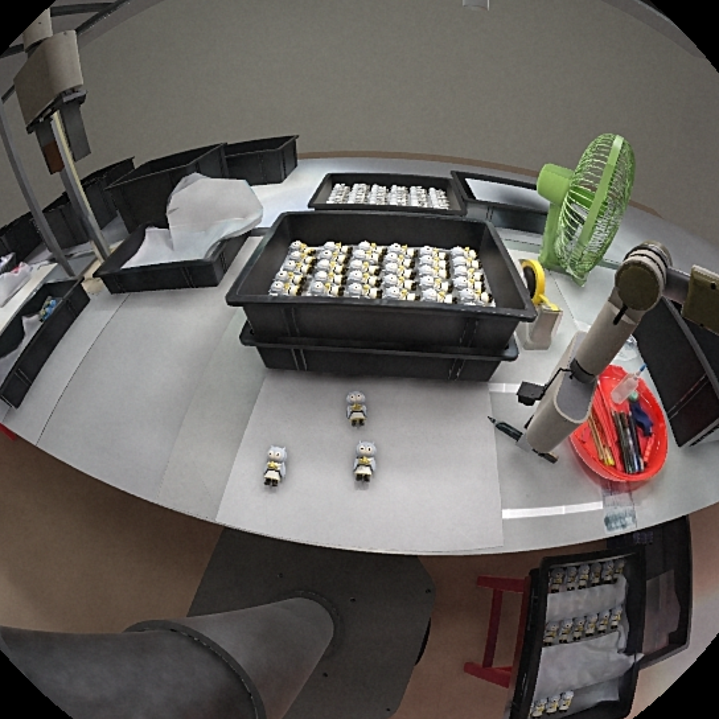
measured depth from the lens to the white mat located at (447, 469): 44.1 cm
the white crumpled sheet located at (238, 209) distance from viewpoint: 72.1 cm
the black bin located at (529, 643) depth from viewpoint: 40.2 cm
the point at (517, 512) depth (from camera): 39.2 cm
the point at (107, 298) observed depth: 74.7 cm
